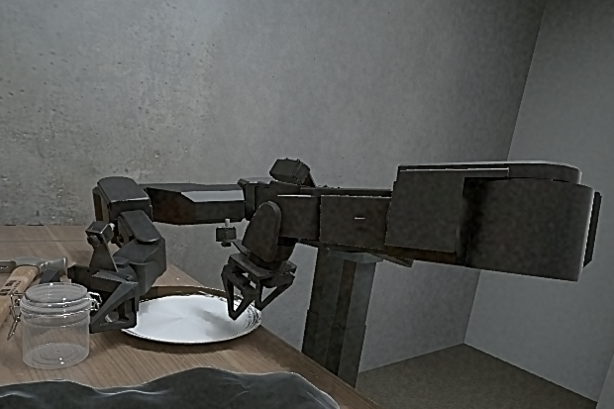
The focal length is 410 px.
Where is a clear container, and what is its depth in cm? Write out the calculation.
Pixel: (59, 313)
Edge pixels: (51, 369), (56, 282)
Size in pixels = √((56 − 51)² + (369 − 282)²) = 87 px
True size ≈ 11.2 cm
Distance = focal length × true size ÷ size in pixels = 410 × 11.2 ÷ 87 = 52.8 cm
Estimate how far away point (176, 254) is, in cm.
158.3
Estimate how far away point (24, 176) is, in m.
1.233
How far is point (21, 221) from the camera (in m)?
1.256
